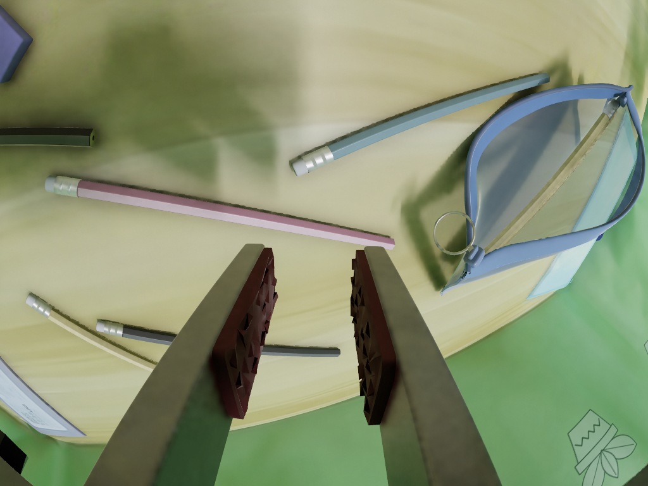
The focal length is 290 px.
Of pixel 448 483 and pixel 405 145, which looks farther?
pixel 405 145

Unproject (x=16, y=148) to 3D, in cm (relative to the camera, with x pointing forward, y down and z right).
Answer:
(6.7, -4.1, -13.4)

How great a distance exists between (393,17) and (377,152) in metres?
0.068

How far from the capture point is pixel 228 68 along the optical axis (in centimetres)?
9.0

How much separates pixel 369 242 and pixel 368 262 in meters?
0.098

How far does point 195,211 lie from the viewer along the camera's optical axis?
0.114m

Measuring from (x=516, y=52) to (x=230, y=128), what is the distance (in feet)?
0.565

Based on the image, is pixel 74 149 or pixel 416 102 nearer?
pixel 74 149

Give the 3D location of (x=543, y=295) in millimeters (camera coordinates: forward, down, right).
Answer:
(425, 100, 416)

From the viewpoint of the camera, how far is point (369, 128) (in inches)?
4.81

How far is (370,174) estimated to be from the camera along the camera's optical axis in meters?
0.142

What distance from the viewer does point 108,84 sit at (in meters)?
0.075

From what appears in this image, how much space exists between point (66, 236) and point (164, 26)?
106mm

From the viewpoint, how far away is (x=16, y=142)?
6.1 cm

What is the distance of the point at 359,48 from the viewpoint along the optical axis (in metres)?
0.101

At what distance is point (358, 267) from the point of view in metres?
0.064

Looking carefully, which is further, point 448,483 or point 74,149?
point 74,149
